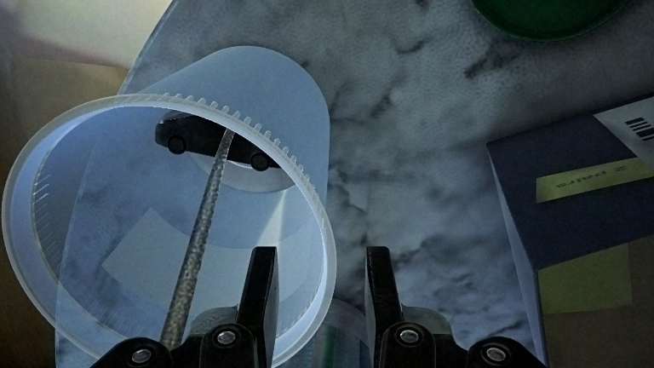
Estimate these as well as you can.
Looking at the point at <465, 172> and the teaspoon @ <184, 301>, what sits nearer the lens is the teaspoon @ <184, 301>.
Of the point at <106, 364> and the point at <441, 140>, the more distant from the viewpoint is the point at <441, 140>.
The scene depth at the point at <237, 31> is 309 mm.
The scene depth at the point at <479, 70> is 306 mm.
The direct distance between the point at <465, 172> and the point at <237, 31> works out to 144 mm.
The z-distance from the camera to the point at <381, 88> is 315 mm.
The real-world distance between the point at <584, 29> and the teaspoon @ <184, 301> is approximately 221 mm.
The depth of the point at <584, 29> is 285 mm.
